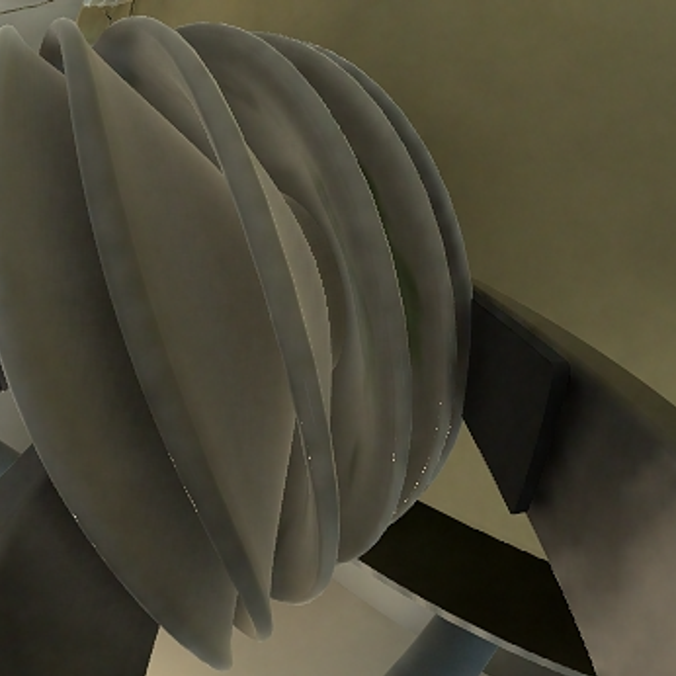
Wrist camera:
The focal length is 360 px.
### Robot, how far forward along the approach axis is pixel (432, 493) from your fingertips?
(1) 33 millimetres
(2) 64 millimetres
2

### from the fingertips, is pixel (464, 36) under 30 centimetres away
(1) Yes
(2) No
1

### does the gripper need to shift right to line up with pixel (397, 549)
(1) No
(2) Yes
2

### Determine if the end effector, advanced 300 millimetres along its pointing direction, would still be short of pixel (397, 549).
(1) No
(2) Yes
1

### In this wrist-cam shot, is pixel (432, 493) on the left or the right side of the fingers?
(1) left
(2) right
2

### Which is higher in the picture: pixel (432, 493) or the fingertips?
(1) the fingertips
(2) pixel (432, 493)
1

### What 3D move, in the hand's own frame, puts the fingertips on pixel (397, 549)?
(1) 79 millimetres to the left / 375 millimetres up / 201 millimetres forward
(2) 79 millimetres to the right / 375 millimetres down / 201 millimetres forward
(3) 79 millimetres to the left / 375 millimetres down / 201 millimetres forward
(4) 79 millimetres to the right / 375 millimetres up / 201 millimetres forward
2

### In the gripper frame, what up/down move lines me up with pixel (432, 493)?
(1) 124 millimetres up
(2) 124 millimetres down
2

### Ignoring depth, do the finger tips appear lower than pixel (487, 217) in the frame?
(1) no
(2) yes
2

